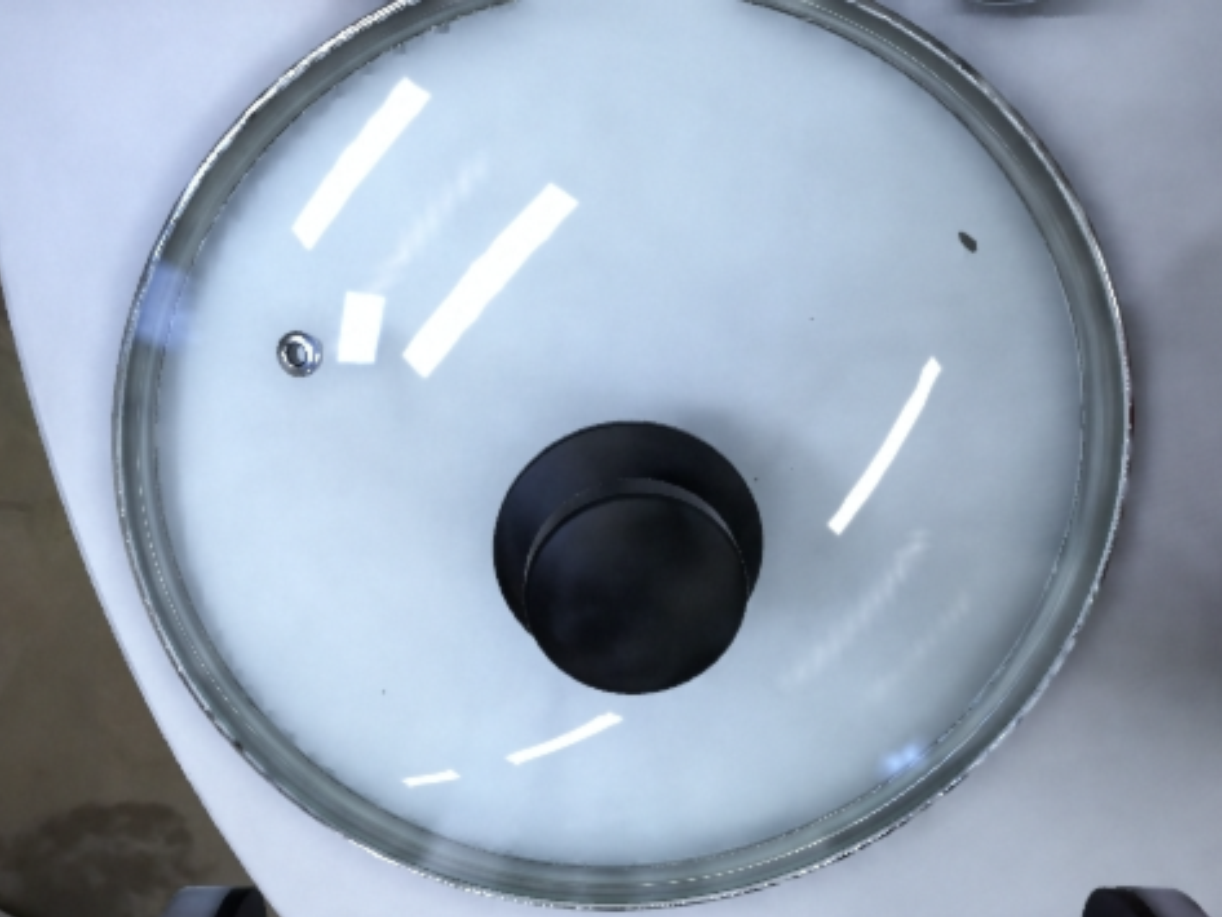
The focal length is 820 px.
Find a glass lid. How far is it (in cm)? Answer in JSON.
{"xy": [409, 365], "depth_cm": 17.4}
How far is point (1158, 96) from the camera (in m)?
0.184
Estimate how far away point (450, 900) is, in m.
0.256
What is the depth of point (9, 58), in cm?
18.0
